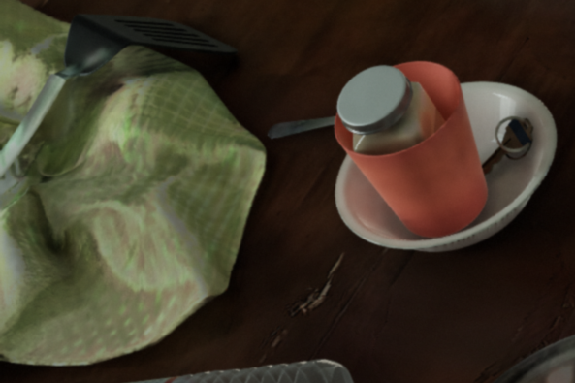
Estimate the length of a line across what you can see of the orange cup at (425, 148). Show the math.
Physical size ≈ 6.9 cm
Edge pixels: (375, 188), (468, 115)
Apparent size = √((468 - 375)² + (188 - 115)²) = 118 px
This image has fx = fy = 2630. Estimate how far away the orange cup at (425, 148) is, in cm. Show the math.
Depth = focal length × physical size / apparent size = 2630 × 6.9 / 118 = 153.8 cm
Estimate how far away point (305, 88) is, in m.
1.710
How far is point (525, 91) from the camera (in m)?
1.576
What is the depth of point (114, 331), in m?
1.583
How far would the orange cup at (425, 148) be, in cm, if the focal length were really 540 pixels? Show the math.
Depth = focal length × physical size / apparent size = 540 × 6.9 / 118 = 31.6 cm
